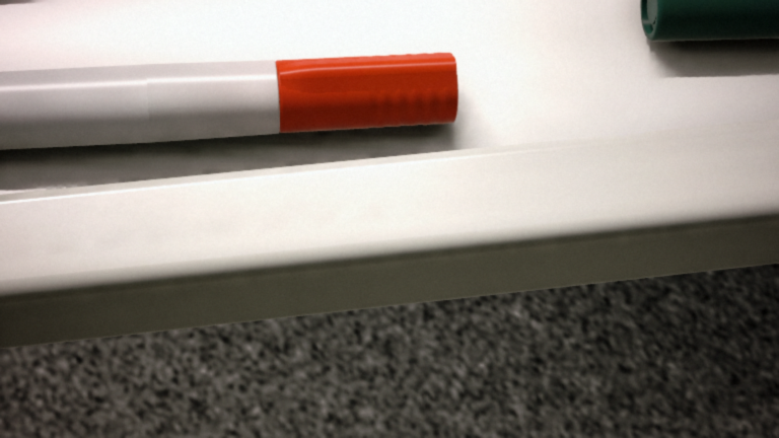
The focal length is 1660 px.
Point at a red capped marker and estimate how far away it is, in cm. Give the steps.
Position in the image: (37, 103)
Endpoints: (137, 65), (140, 142)
Size in the image = √((140 − 137)² + (142 − 65)²) = 77 px
Physical size ≈ 1.8 cm
Distance = focal length × physical size ÷ size in the image = 1660 × 1.8 ÷ 77 = 38.8 cm
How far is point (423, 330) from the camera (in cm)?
111.3
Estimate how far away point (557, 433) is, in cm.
108.1
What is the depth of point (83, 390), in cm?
107.3
